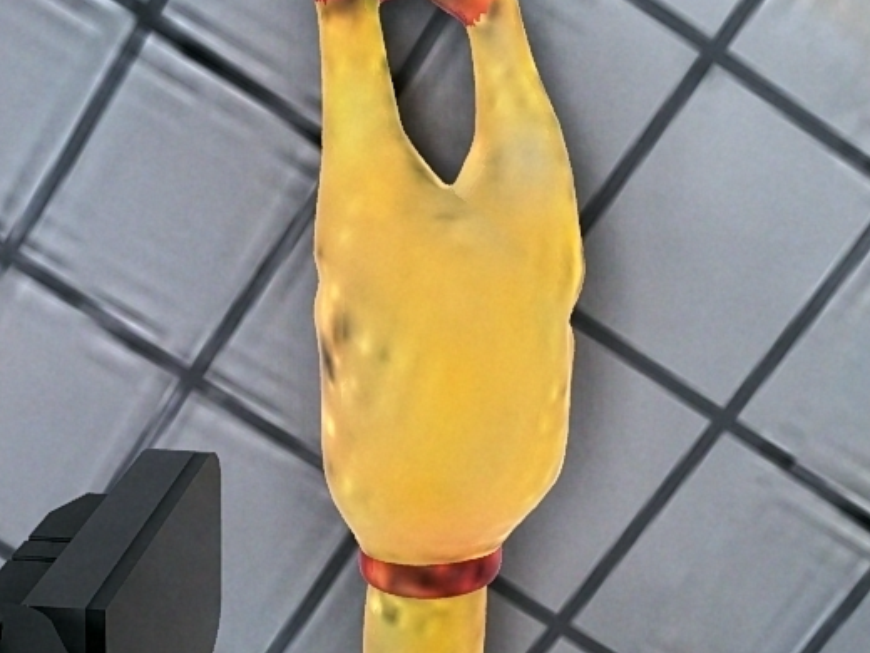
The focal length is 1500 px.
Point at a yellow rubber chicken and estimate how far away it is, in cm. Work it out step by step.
Position in the image: (464, 303)
Edges: (314, 304), (578, 296)
Size in pixels = sqrt((578 - 314)**2 + (304 - 296)**2) = 264 px
Physical size ~ 4.0 cm
Distance from the camera = focal length * physical size / size in pixels = 1500 * 4.0 / 264 = 22.7 cm
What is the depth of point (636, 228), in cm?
24.4
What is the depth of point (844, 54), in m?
0.235
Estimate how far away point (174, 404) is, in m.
0.255
